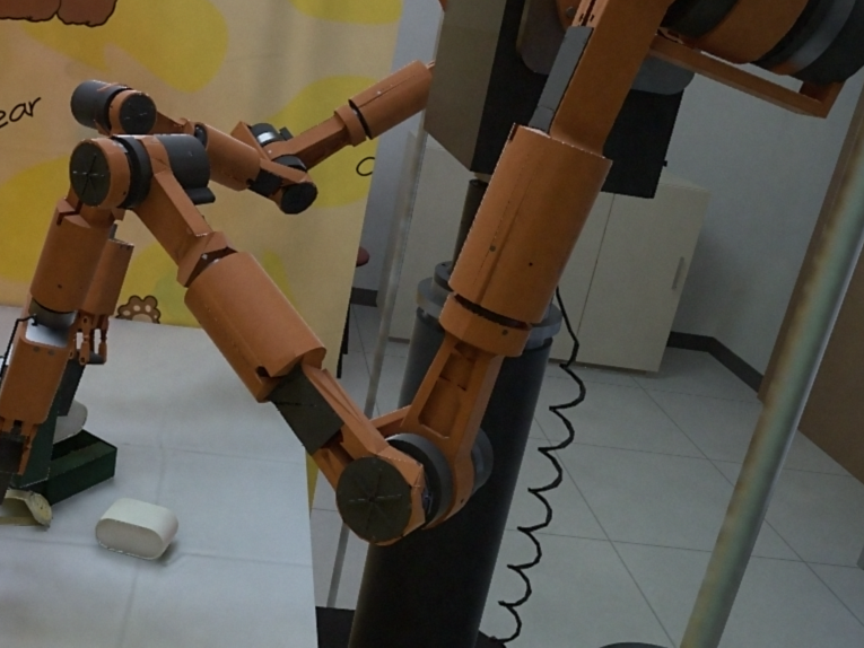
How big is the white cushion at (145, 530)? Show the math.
Physical size ≈ 7.5 cm
Edges: (100, 519), (172, 538)
Size in the image = √((172 - 100)² + (538 - 519)²) = 74 px
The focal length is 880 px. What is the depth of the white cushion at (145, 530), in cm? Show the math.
Depth = focal length · physical size / size in the image = 880 · 7.5 / 74 = 89.2 cm
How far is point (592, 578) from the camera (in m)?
2.31
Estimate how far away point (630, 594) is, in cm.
226.5
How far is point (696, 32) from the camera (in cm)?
52.9
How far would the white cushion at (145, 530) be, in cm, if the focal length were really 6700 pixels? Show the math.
Depth = focal length · physical size / size in the image = 6700 · 7.5 / 74 = 679.1 cm
